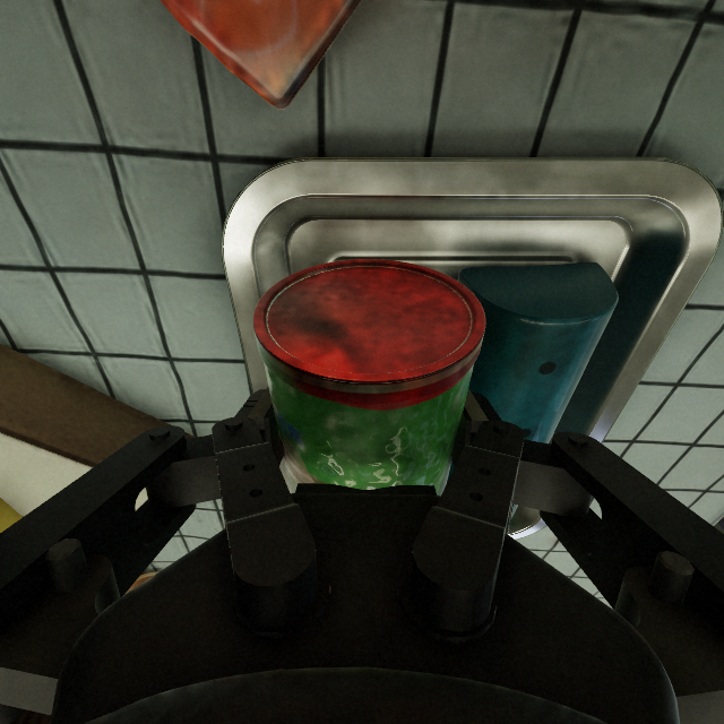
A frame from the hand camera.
Q1. Estimate how far from the lens point (114, 552) is. A rough figure will do.
A1. 8 cm, roughly.

Q2. In terms of depth, which comes first from the camera: point (194, 592) or point (275, 316)?
A2. point (194, 592)

Q3. How far does point (258, 249) lie from the point of view of this shot? A rough figure will do.
A3. Point (258, 249) sits about 14 cm away.

Q4. Tell me the distance from the camera to point (516, 406). A rough figure will do.
A4. 16 cm or so.

